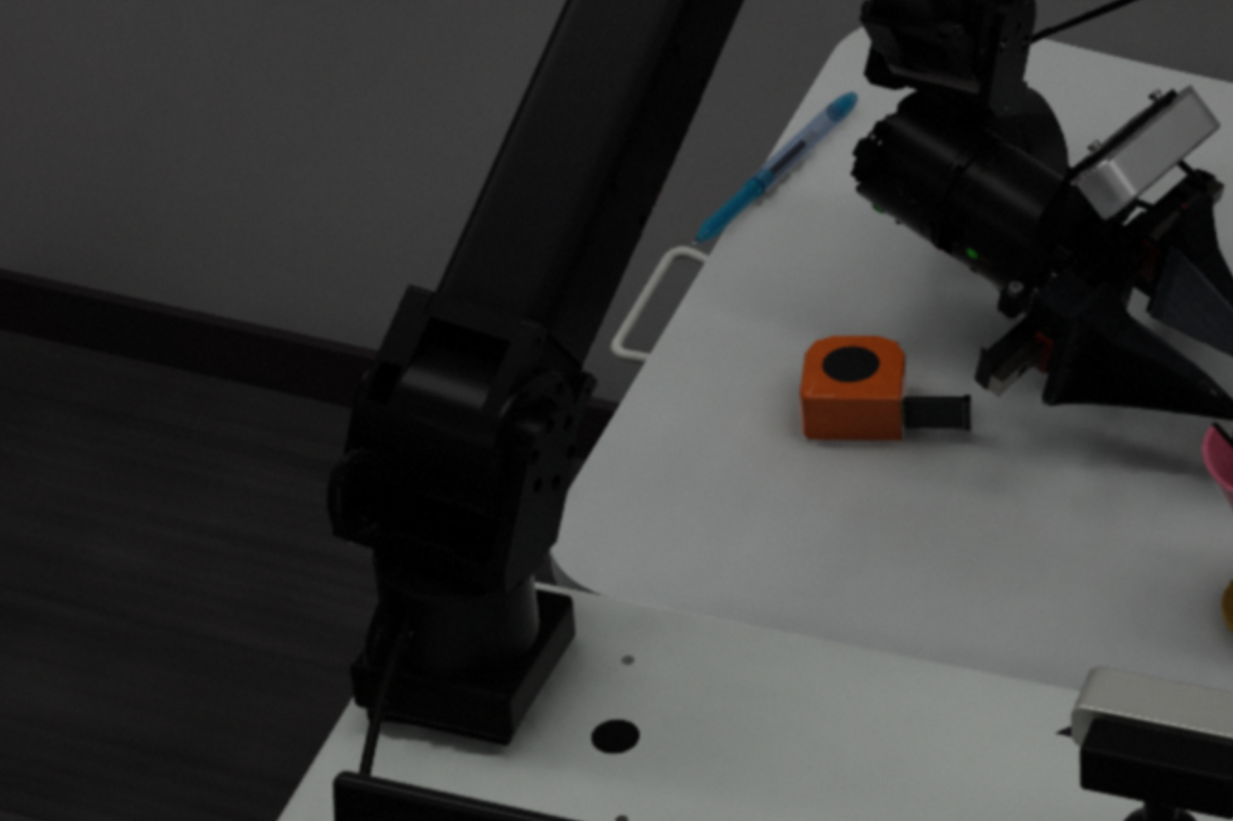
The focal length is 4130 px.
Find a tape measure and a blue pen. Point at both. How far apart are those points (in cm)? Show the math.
Tape measure: pixel (864, 379), depth ≈ 185.8 cm
Blue pen: pixel (767, 171), depth ≈ 200.6 cm
Gap across the image ≈ 11.6 cm
Depth gap = 200.6 − 185.8 = 14.8 cm
Distance = √(gap across the image² + depth gap²) = √(11.6² + 14.8²) = 18.8 cm
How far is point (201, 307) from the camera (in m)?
2.967
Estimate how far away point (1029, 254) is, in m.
1.820
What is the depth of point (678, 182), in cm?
270.8
